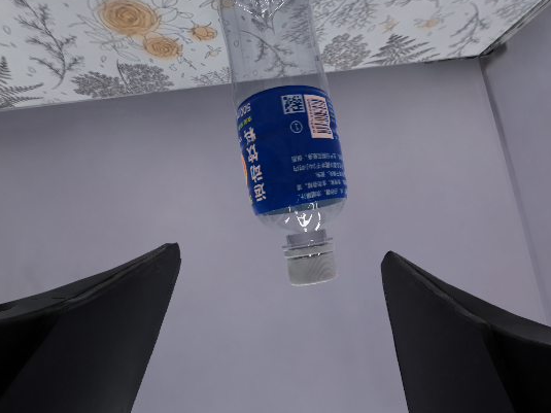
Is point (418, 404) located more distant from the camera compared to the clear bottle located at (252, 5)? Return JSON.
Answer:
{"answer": false}
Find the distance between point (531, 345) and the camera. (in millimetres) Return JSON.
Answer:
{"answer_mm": 62}
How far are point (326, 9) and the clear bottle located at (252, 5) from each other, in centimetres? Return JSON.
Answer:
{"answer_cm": 9.6}
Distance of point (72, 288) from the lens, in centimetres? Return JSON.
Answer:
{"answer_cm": 9.2}
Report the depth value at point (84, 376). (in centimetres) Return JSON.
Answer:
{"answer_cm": 8.9}
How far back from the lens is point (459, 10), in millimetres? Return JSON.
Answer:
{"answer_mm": 287}
